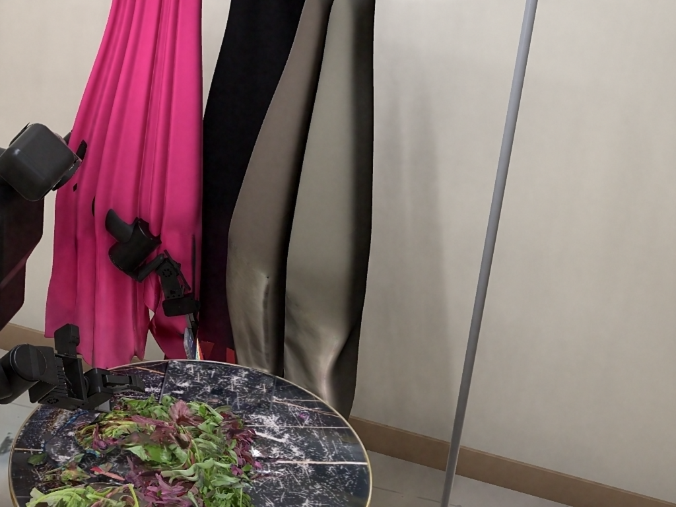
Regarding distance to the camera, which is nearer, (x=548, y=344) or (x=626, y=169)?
(x=626, y=169)

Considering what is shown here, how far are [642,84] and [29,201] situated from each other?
159.5 cm

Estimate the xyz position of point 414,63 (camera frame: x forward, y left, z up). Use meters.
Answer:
(4.434, -0.195, 0.484)

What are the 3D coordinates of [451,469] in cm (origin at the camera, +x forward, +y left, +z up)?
(442.5, -28.7, -54.8)

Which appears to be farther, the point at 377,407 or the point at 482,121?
the point at 377,407

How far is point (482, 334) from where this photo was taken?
15.677 ft

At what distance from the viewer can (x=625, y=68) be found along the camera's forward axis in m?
4.269

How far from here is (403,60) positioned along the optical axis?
4440 millimetres

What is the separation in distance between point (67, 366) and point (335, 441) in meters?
0.723

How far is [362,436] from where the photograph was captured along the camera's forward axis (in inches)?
199.38

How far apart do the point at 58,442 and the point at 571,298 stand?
151.6cm

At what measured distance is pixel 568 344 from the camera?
4.712 metres

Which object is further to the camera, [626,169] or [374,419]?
[374,419]

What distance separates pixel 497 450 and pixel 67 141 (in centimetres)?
166.3

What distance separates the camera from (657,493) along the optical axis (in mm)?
4863

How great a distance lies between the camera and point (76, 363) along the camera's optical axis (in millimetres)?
3434

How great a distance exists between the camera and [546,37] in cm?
429.2
